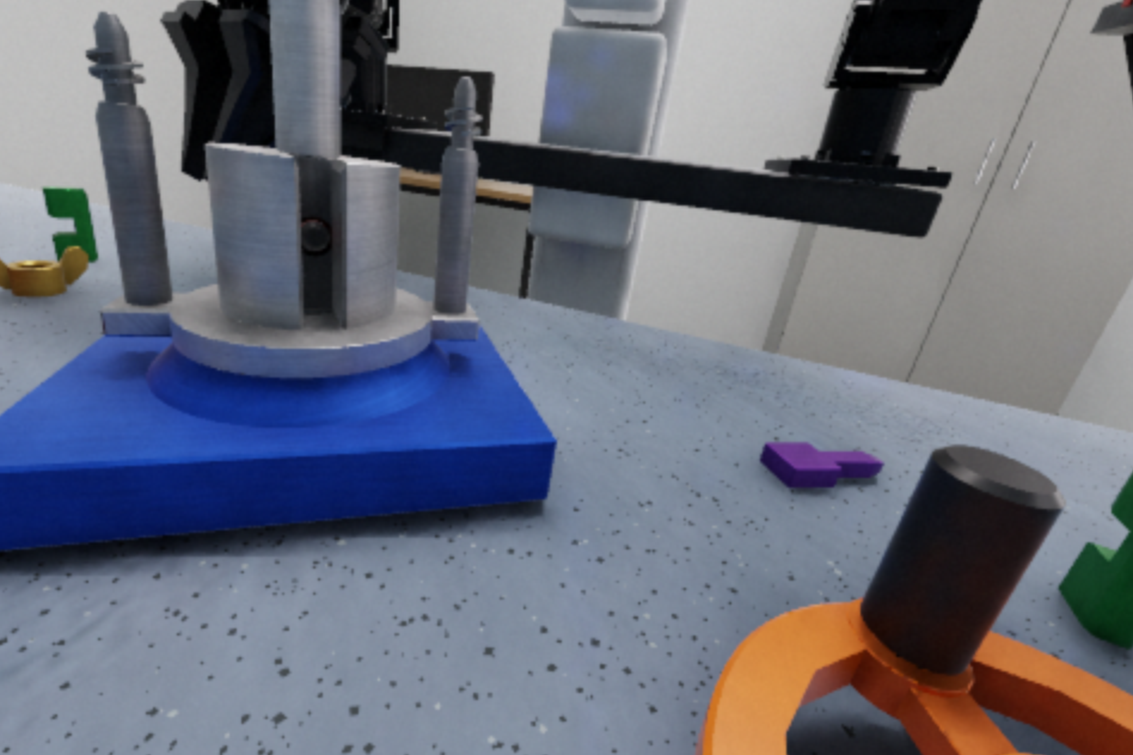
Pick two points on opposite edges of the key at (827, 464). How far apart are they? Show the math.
Physical span ≈ 4.7 cm
Edges: (762, 464), (884, 464)
Apparent span = 884 - 762 = 122 px
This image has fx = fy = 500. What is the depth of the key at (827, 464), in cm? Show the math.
Distance from the camera = focal length * physical span / apparent span = 500 * 4.7 / 122 = 19.3 cm
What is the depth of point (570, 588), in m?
0.126
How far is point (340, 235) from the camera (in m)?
0.144
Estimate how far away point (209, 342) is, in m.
0.134
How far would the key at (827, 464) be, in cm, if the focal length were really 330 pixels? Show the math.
Distance from the camera = focal length * physical span / apparent span = 330 * 4.7 / 122 = 12.7 cm
